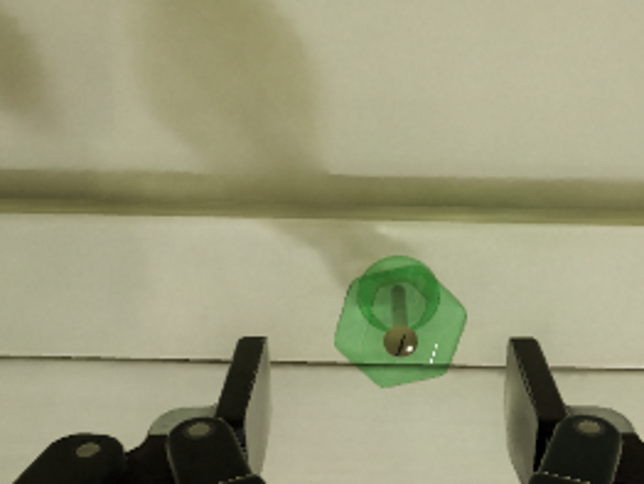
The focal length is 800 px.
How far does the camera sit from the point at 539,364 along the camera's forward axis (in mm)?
169

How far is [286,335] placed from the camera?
21.8 centimetres

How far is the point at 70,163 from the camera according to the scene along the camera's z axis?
21.2cm

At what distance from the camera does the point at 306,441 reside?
0.766 feet

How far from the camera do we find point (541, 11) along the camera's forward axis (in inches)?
7.48

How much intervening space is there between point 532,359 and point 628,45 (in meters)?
0.081

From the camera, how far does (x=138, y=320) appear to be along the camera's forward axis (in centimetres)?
21.9

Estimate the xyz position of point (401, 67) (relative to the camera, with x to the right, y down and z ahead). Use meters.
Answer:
(0.020, -0.042, 0.197)

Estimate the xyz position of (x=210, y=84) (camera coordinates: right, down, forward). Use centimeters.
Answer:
(-2.7, -3.9, 20.2)

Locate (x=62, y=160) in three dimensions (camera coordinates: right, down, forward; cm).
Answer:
(-6.6, -2.1, 21.2)

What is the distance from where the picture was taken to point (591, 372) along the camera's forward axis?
218 mm

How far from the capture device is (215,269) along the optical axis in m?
0.212

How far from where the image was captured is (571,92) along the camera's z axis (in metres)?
0.196

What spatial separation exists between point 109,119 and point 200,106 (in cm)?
2.3
